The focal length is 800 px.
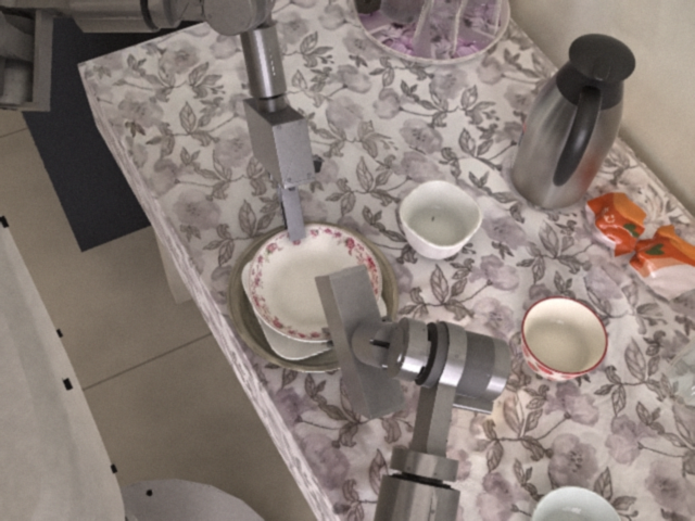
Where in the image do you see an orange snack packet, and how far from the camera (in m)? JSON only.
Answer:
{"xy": [653, 259], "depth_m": 1.171}

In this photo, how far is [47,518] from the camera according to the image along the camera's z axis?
332mm

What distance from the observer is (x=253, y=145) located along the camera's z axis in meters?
1.126

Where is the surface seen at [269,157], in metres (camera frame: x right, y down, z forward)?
(-0.100, -0.133, 1.037)

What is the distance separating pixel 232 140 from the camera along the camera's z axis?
128.1cm

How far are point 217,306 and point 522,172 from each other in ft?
1.637

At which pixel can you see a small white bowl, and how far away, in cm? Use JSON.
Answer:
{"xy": [432, 217], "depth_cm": 121.6}

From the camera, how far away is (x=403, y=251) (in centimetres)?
119.1

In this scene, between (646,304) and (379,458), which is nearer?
(379,458)

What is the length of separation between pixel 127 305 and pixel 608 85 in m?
1.294

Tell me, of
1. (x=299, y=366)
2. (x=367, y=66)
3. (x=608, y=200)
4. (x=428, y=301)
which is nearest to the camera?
(x=299, y=366)

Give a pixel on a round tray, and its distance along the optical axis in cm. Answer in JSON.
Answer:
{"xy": [403, 34], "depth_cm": 142.3}

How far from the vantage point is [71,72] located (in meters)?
1.547

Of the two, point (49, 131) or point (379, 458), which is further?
point (49, 131)

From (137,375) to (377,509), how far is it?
125.4cm

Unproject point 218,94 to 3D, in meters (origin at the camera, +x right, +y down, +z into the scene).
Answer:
(-0.213, -0.274, 1.329)

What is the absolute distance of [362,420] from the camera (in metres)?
1.052

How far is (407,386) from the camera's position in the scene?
1080 millimetres

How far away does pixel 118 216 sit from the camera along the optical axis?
1.970m

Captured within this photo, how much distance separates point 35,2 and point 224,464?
109.1 centimetres

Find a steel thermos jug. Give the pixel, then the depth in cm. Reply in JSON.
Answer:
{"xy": [559, 174], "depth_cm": 108.9}
